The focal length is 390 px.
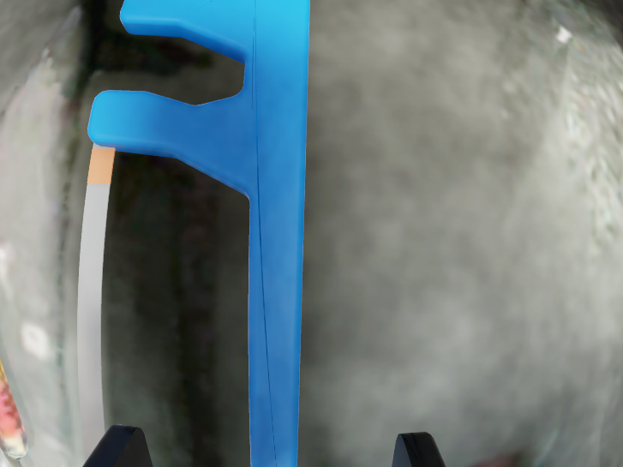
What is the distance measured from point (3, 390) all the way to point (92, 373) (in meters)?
0.055

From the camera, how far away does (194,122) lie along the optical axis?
16.1 centimetres

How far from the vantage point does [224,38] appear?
0.168 m

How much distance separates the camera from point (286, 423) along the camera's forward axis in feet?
0.489

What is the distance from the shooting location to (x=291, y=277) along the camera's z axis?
15.8 cm

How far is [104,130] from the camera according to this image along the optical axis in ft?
0.516

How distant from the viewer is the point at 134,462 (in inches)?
2.55

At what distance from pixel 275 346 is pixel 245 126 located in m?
0.093

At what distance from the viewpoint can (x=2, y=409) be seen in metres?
0.136

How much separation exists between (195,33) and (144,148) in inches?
2.52

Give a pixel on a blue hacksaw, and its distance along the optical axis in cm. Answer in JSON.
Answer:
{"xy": [184, 6], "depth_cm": 16.9}

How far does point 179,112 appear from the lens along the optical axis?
0.529 ft

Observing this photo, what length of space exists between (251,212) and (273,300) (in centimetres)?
3.7

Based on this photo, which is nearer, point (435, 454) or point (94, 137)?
point (435, 454)

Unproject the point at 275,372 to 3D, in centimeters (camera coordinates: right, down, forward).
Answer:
(-1.4, 5.6, 15.2)

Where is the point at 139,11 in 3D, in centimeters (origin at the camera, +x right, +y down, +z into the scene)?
(-8.9, -11.3, 16.7)

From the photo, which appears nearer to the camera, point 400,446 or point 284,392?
point 400,446
